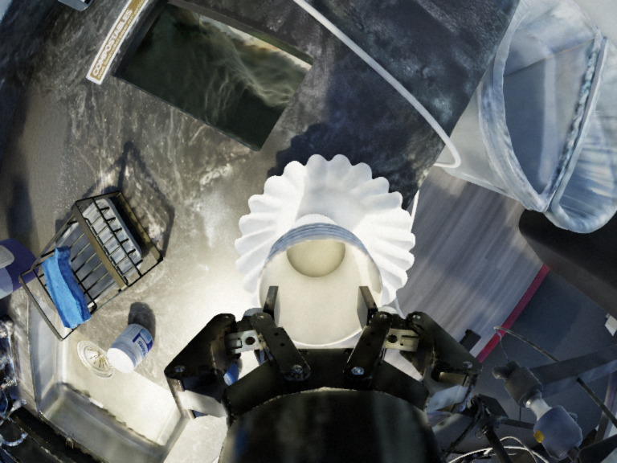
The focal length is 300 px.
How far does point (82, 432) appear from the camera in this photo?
0.547 metres

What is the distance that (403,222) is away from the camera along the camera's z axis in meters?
0.286

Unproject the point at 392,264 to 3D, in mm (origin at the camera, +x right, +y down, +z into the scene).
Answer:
(89, 34, 303)

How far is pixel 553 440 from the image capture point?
108 mm

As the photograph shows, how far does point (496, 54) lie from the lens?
39.2cm

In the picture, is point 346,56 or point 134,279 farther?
point 134,279

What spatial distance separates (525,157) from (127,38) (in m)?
0.814

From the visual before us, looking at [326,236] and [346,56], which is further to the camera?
[346,56]

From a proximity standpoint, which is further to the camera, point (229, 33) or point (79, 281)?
point (229, 33)

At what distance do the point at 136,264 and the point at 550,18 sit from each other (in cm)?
98.8

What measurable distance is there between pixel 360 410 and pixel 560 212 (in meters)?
0.646

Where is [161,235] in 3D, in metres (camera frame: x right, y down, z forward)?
(-0.185, 0.005, 0.343)

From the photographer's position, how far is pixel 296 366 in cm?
10.8

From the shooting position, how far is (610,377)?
0.740 ft

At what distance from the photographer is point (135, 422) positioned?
639 millimetres

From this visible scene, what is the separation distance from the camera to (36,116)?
0.295 metres

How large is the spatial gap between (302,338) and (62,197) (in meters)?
0.397
